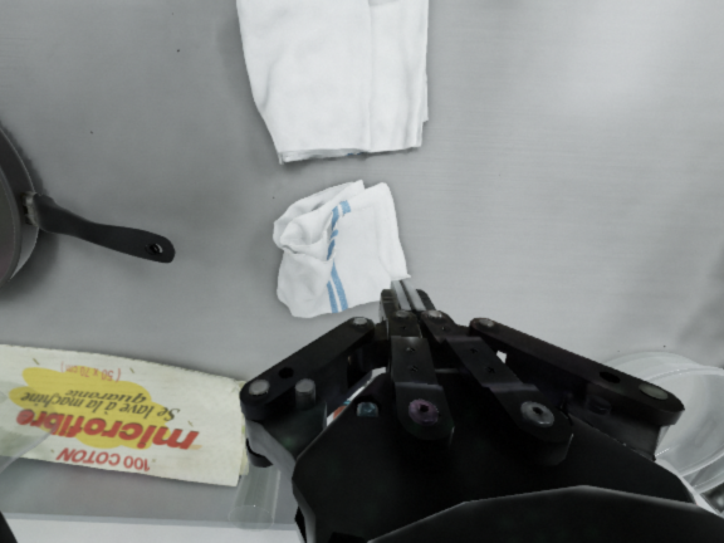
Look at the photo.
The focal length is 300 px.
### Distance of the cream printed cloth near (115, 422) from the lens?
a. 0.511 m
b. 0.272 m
a. 0.511 m

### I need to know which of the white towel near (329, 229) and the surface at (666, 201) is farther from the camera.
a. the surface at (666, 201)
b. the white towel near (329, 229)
a. the surface at (666, 201)

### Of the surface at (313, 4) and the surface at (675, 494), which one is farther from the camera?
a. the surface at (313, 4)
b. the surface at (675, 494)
a. the surface at (313, 4)

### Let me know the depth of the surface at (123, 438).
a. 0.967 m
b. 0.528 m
b. 0.528 m

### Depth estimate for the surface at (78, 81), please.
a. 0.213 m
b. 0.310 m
b. 0.310 m

